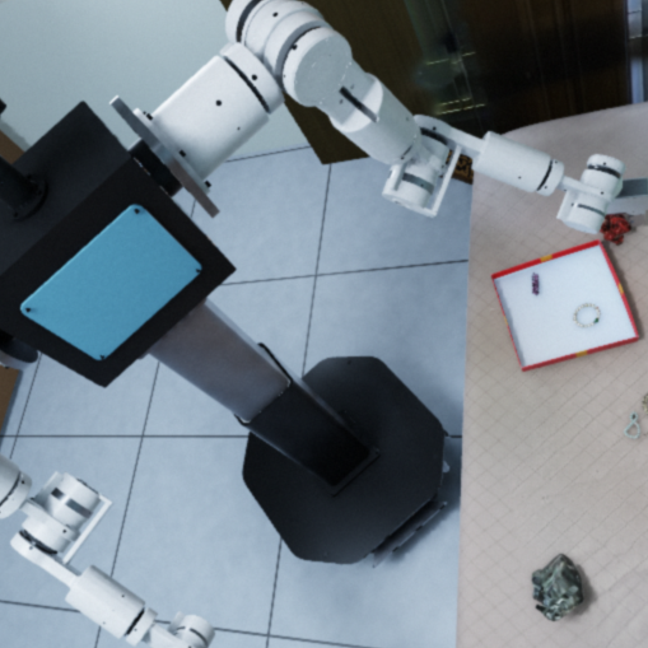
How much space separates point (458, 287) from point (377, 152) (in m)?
1.205

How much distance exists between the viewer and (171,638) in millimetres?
1180

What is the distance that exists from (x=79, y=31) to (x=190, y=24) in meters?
0.406

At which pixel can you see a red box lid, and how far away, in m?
[564, 289], 1.695 m

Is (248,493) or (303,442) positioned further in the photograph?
(248,493)

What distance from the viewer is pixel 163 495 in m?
2.324

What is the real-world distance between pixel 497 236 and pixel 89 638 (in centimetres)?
176.7

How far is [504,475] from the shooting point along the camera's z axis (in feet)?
5.122

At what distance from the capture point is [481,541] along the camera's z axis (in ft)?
4.970

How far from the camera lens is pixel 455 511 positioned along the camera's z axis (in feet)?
6.407

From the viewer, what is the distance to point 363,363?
1975 mm

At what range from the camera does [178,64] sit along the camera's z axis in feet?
8.206

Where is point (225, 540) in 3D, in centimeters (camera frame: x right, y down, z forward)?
(-31.0, 68.4, 216.8)

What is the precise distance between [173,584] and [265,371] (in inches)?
45.78

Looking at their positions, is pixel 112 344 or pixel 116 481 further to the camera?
pixel 116 481

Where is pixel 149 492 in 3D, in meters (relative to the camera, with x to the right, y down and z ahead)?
(-0.598, 0.576, 2.351)

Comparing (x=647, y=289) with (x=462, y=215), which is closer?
(x=647, y=289)

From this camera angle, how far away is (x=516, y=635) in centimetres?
140.7
